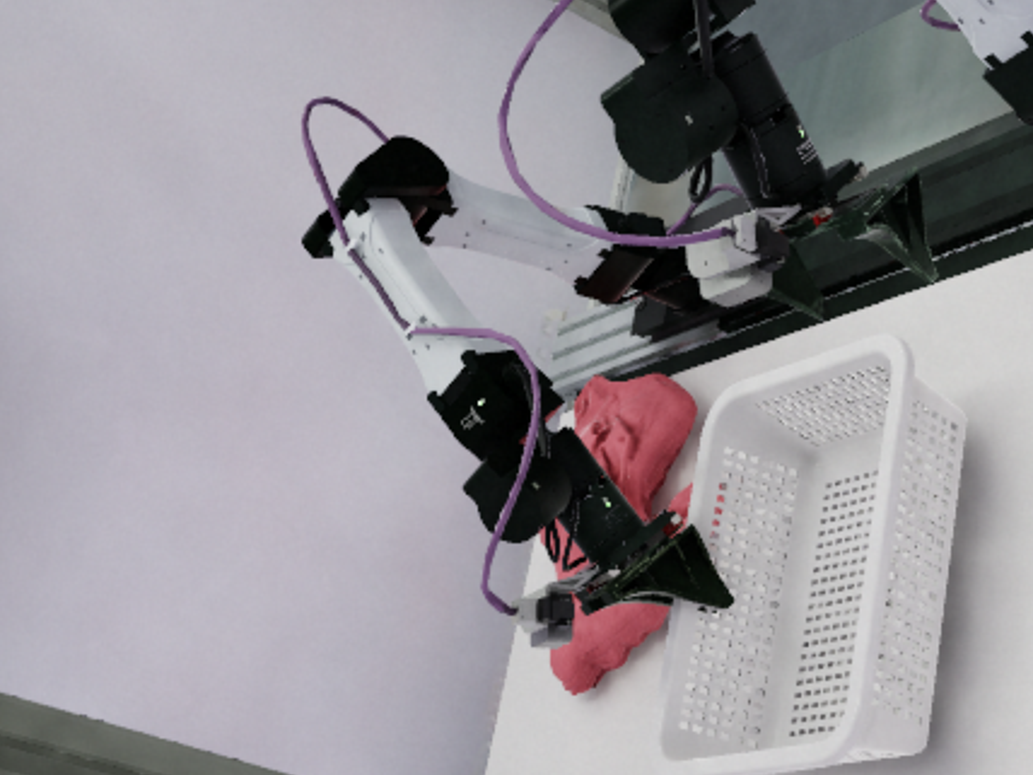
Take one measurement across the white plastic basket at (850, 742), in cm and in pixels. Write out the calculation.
True size ≈ 35.8 cm
Edges: (784, 772), (837, 347)
Size in the image = √((837 − 784)² + (772 − 347)²) = 428 px
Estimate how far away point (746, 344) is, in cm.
219.4
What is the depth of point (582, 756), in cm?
212.3
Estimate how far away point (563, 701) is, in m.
2.187
